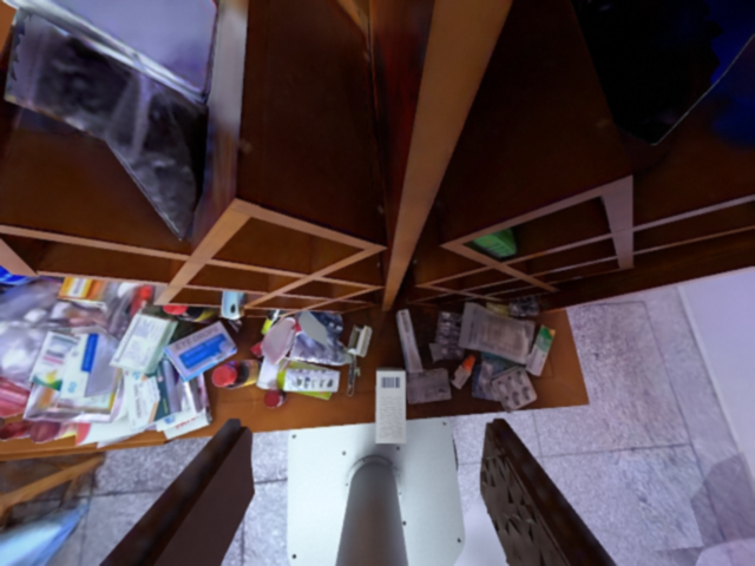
How far across, left or right, is the dark plastic bag at (127, 98) from the jaws?
Answer: Left: 0.143 m
Which is nearer the fingertip pads, the spot at (297, 389) or the spot at (19, 5)?
Answer: The spot at (19, 5)
Is the spot at (317, 357) within a radius of 0.2 m around the gripper fingertips? Yes or no?
Answer: No
Where along the depth axis is the dark plastic bag at (127, 98), counting from the camera?
Answer: 0.149 m
Which one, up or down in the camera frame, makes the tool point straight at the dark plastic bag at (127, 98)?
Answer: Up
